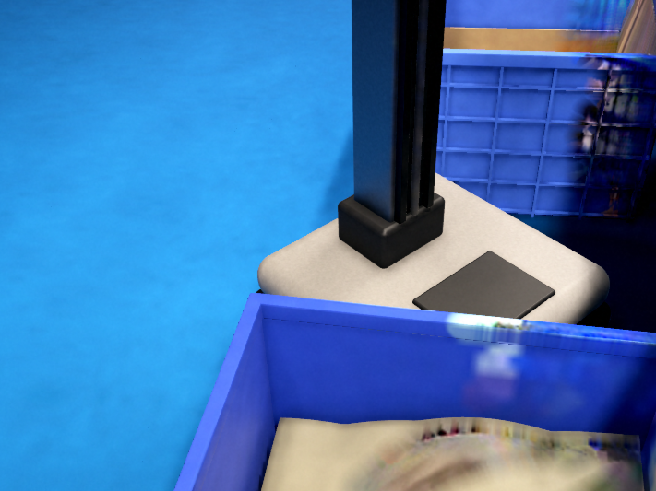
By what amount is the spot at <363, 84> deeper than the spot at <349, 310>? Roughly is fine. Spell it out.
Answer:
Twenty-three centimetres.
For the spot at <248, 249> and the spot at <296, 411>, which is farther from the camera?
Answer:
The spot at <248, 249>.
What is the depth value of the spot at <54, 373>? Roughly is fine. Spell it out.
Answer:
One hundred fifty-six centimetres.
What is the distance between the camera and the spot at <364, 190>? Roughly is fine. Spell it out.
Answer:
One hundred forty-four centimetres.
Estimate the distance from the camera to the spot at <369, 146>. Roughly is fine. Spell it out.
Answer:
One hundred thirty-seven centimetres.
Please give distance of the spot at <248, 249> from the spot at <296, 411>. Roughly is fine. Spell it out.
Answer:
Sixty-six centimetres.
